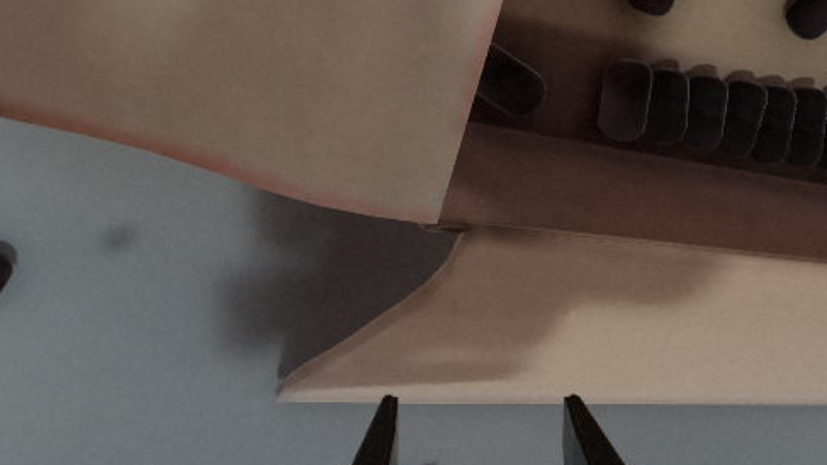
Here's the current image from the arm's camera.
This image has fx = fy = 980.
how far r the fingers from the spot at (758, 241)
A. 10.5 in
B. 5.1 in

B. 5.1 in

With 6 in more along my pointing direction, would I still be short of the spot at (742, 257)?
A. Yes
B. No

B. No

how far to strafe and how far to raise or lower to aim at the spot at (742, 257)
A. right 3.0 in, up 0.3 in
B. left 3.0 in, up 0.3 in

A. right 3.0 in, up 0.3 in

